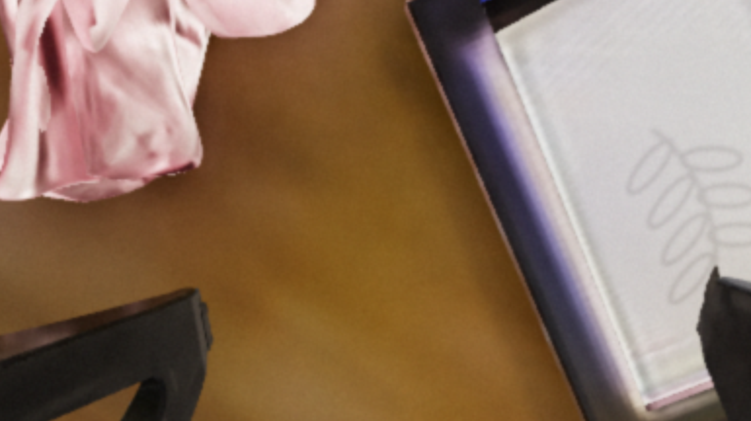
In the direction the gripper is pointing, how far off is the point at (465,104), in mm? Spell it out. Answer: Sixty-six millimetres.
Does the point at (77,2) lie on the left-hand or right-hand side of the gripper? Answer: Left.
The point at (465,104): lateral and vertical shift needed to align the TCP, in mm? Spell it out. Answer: Right by four millimetres and up by twenty-four millimetres.
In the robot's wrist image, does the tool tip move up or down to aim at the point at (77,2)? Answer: Up.
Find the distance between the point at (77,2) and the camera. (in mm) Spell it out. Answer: One hundred twenty-six millimetres.
